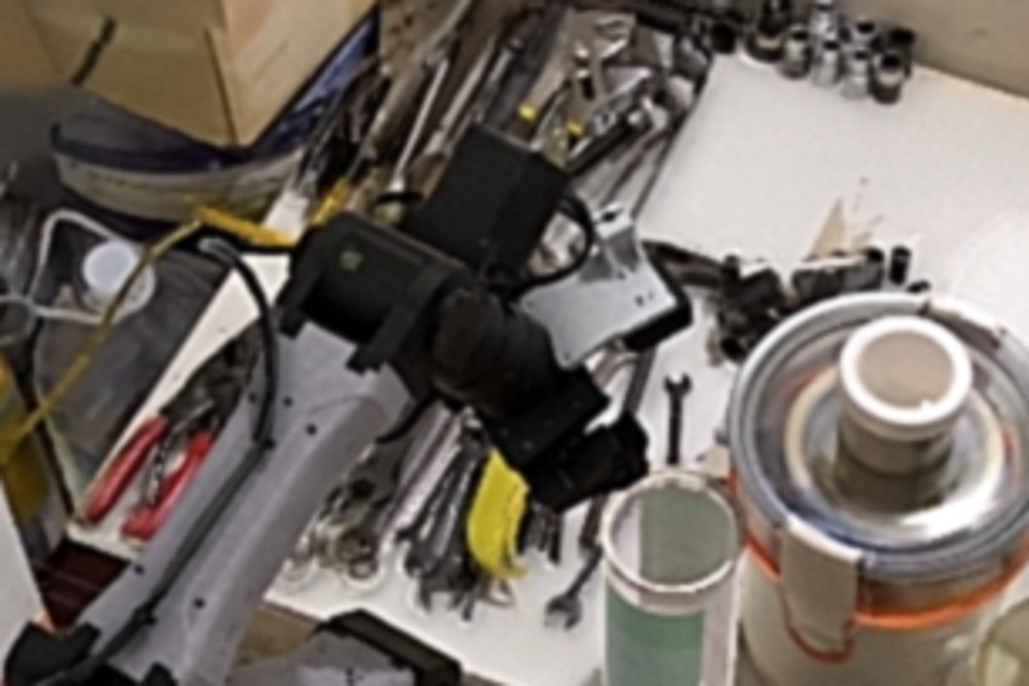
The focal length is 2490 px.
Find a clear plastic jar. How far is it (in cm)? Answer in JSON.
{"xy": [684, 620], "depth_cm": 144.4}
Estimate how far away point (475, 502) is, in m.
1.625
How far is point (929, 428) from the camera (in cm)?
138.1
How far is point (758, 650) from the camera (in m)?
1.571
